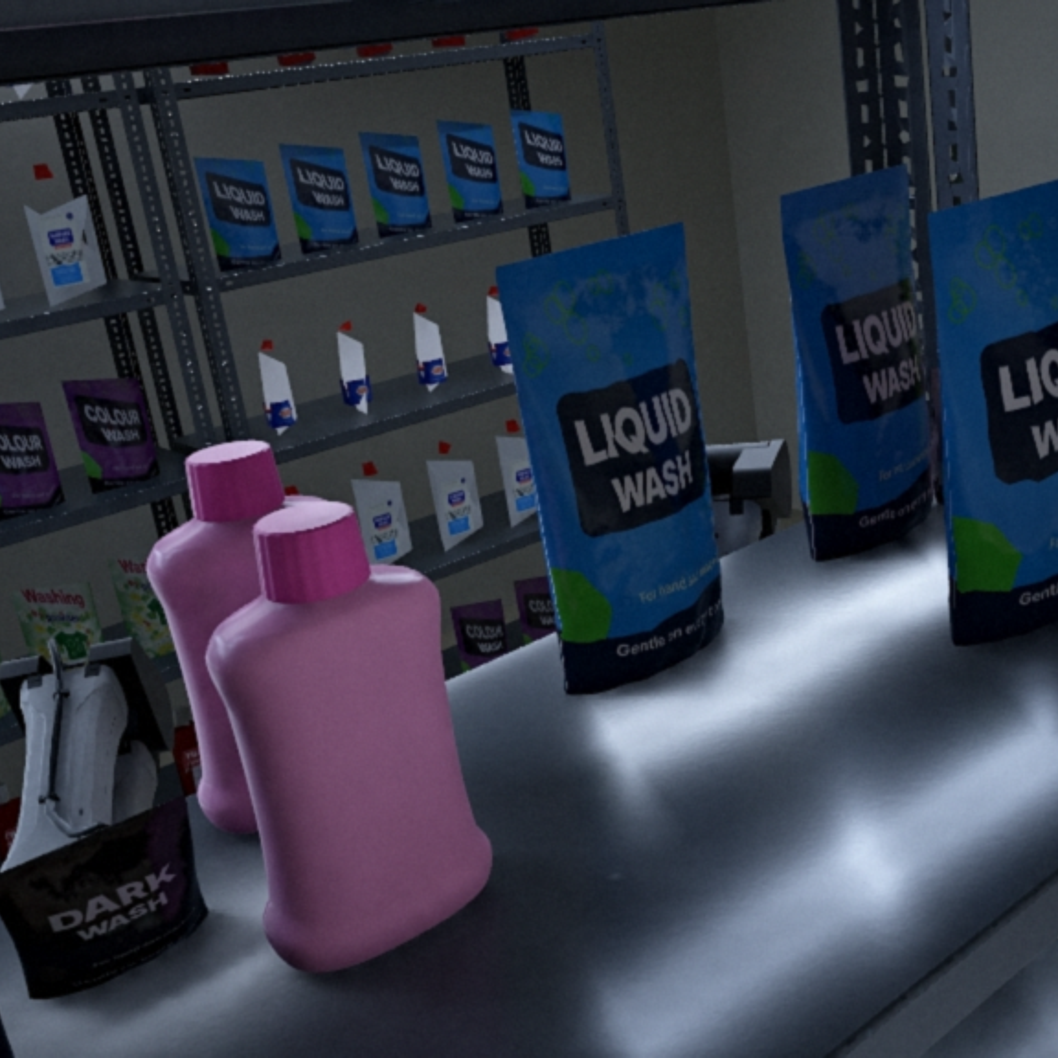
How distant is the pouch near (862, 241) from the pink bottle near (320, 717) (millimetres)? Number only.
523
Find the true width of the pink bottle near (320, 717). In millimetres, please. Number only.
85
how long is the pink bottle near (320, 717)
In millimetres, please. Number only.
183
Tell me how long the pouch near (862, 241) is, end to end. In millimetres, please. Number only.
241
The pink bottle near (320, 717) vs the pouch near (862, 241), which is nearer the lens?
pink bottle
